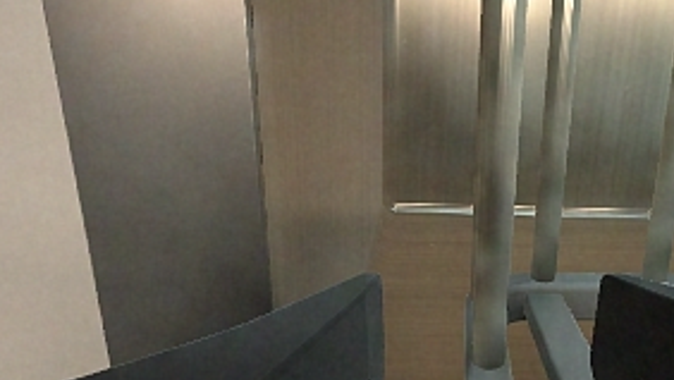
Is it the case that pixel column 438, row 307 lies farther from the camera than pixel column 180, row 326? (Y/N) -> Y
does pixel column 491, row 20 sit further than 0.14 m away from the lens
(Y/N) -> N
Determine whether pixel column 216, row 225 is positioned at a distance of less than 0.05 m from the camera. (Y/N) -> N
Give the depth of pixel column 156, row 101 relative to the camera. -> Approximately 0.071 m
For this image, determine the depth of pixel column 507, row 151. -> Approximately 0.085 m
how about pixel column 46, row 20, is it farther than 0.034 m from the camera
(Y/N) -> Y
